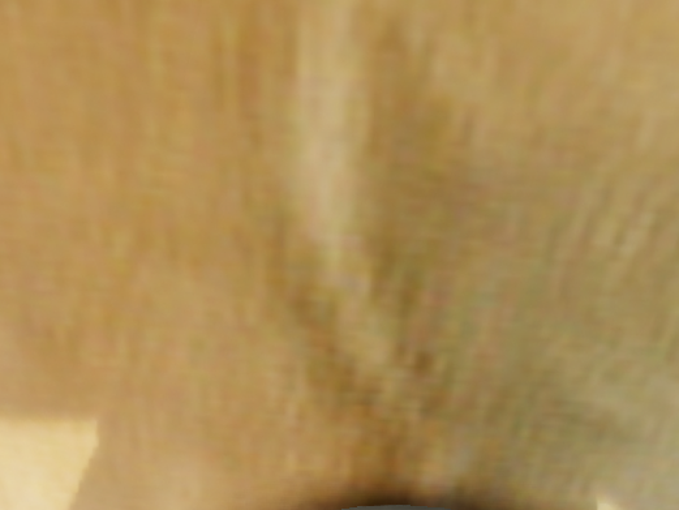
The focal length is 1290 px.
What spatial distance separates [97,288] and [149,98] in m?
0.017

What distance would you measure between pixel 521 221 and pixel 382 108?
0.013m

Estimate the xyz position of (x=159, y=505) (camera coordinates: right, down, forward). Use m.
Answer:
(-0.015, 0.020, 0.105)

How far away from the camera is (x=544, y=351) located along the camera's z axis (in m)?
0.090

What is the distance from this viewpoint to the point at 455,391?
0.094 metres

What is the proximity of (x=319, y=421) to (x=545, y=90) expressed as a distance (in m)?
0.034

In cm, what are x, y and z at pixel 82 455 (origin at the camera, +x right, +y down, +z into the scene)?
(-2.0, 1.5, 10.0)

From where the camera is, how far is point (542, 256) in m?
0.083

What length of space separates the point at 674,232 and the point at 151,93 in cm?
3.4

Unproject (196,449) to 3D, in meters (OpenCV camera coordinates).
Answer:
(-0.011, 0.015, 0.099)

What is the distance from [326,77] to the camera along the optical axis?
0.074m

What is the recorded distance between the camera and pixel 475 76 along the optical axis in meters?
0.073

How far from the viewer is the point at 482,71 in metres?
0.073

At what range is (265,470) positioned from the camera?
101 millimetres

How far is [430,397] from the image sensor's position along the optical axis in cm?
9.4

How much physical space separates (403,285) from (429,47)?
0.019 m

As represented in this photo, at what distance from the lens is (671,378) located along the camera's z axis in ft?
0.302
